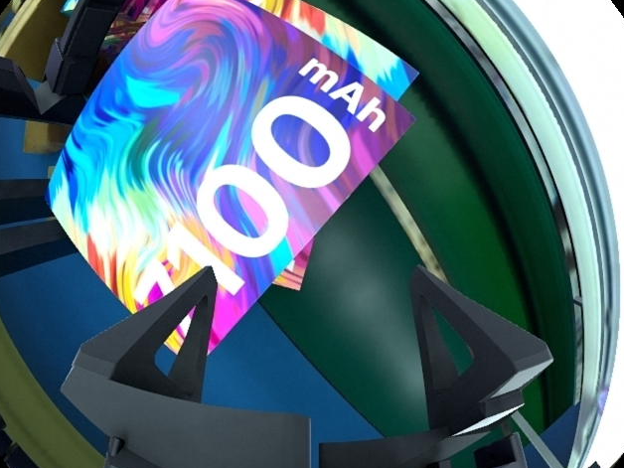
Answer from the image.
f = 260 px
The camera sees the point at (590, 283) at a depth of 0.140 m.
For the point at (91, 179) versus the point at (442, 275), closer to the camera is the point at (91, 179).
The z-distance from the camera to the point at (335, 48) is 0.197 m.
